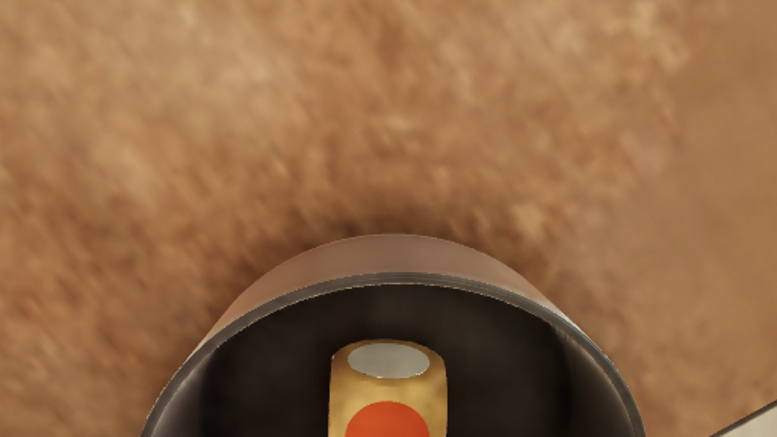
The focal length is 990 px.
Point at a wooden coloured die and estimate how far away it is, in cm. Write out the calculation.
Position in the image: (378, 407)
Opposite edges: (329, 413), (447, 413)
Size in the image = 447 - 329 = 118 px
True size ≈ 2.1 cm
Distance = focal length × true size / size in the image = 990 × 2.1 / 118 = 17.6 cm
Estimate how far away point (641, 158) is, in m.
0.182
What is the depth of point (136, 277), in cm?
19.1
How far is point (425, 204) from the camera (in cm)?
18.5
